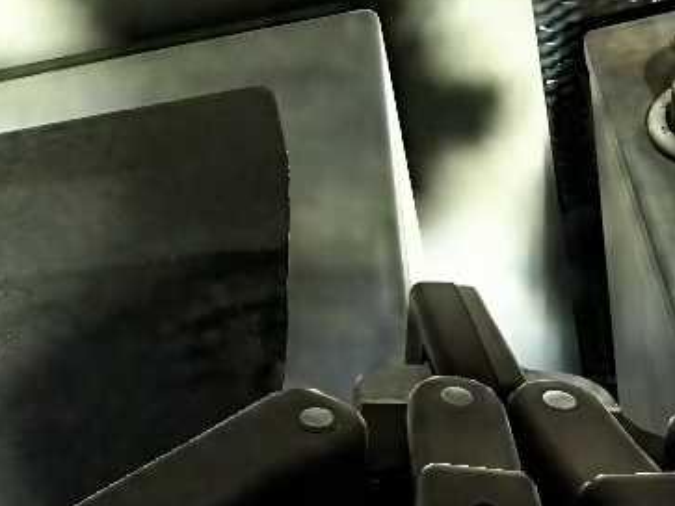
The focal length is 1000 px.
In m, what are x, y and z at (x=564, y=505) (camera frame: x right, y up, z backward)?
(0.024, -0.027, -0.113)

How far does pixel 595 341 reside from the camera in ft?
2.024

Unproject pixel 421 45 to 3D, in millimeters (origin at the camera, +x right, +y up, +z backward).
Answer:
(36, 92, -447)

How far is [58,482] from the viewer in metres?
0.275

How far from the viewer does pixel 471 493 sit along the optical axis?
0.101 m

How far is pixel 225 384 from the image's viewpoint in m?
0.286

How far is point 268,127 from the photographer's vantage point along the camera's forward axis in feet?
1.168

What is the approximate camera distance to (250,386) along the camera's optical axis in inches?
11.17

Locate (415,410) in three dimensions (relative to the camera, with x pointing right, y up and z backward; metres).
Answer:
(0.009, -0.019, -0.125)

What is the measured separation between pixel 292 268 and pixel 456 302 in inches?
5.98

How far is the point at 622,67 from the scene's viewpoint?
0.387 metres

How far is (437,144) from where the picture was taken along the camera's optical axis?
0.492 meters

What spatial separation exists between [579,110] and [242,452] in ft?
1.295

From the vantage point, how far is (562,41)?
44.6 cm
